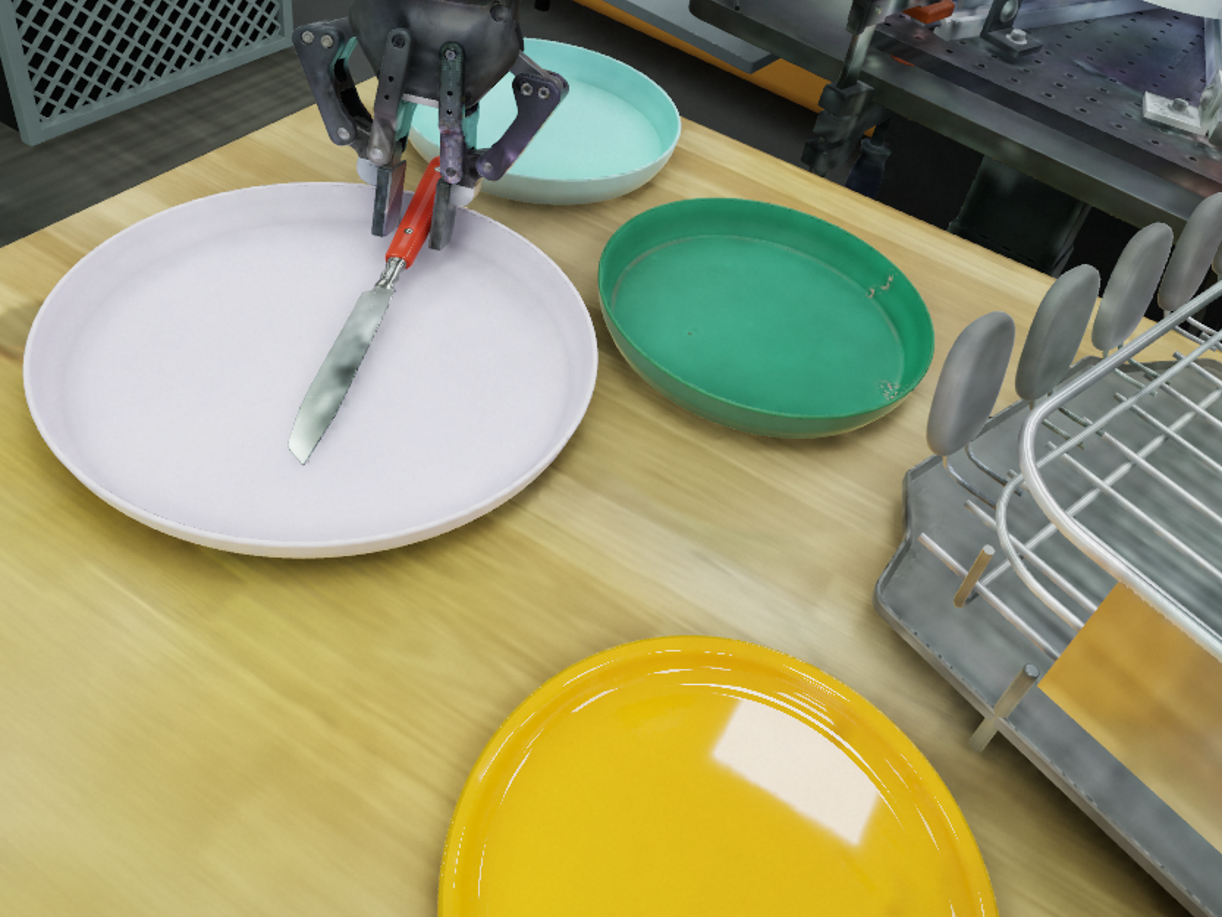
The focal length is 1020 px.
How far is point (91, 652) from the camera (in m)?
0.355
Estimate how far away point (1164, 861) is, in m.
0.341
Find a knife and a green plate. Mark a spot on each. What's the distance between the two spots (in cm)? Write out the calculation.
Knife: pixel (363, 324), depth ≈ 48.3 cm
Green plate: pixel (779, 292), depth ≈ 58.3 cm
Difference in the image plane ≈ 21.0 cm
Depth difference = 58.3 - 48.3 = 10.0 cm
Total distance = √(difference in the image plane² + depth difference²) = √(21.0² + 10.0²) = 23.3 cm
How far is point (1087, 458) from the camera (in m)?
0.498
